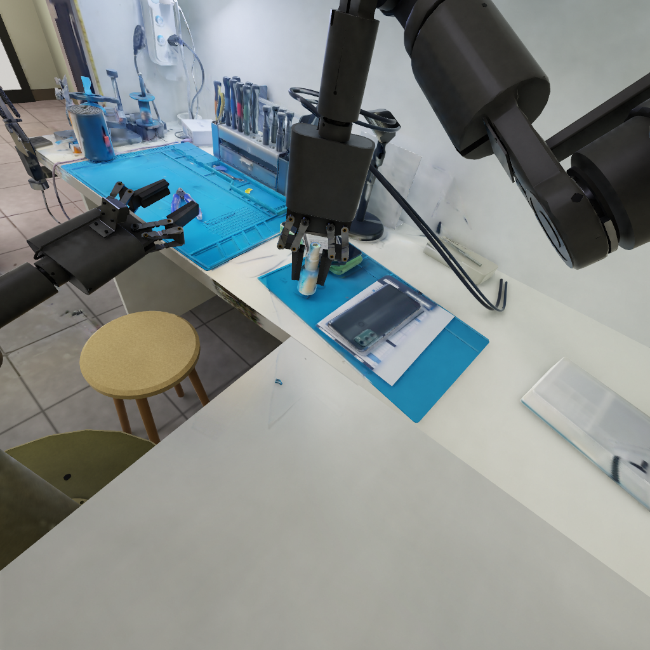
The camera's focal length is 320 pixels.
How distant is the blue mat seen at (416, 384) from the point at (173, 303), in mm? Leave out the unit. 1220
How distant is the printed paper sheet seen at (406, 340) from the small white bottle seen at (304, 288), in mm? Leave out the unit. 183
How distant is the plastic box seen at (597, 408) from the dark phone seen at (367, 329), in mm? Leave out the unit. 336
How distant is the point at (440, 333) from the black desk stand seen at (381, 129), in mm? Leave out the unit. 326
